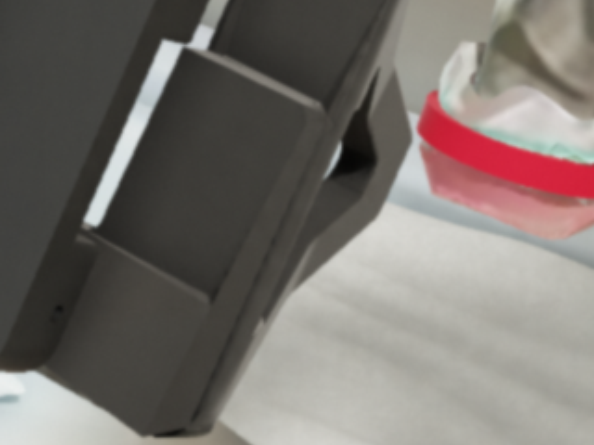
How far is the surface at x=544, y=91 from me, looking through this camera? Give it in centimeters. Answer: approximately 63.8 centimeters
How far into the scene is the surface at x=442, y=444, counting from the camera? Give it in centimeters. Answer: approximately 85.8 centimeters
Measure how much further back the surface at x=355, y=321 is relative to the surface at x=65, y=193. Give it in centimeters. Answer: approximately 46.6 centimeters
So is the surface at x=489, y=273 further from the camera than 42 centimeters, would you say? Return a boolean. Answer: true
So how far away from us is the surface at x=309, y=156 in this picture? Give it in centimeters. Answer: approximately 43.7 centimeters
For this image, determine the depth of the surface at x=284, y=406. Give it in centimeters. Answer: approximately 86.3 centimeters
